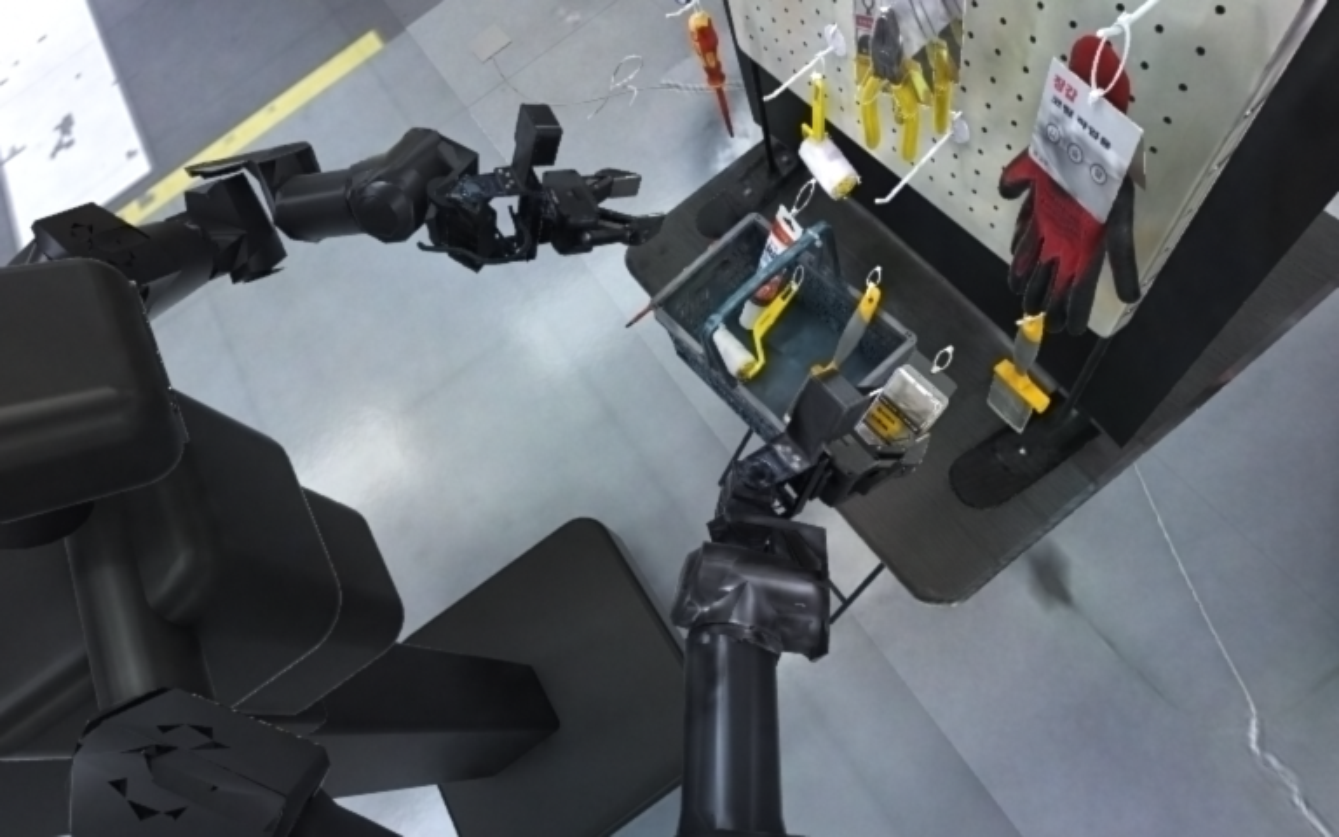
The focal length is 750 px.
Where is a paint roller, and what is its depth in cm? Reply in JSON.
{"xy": [820, 164], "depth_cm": 91.9}
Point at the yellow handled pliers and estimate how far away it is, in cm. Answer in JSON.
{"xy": [890, 28], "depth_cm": 52.7}
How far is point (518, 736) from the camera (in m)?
1.359
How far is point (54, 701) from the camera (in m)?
0.490
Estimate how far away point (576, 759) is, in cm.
146.2
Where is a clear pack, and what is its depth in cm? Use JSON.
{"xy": [917, 410], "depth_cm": 75.3}
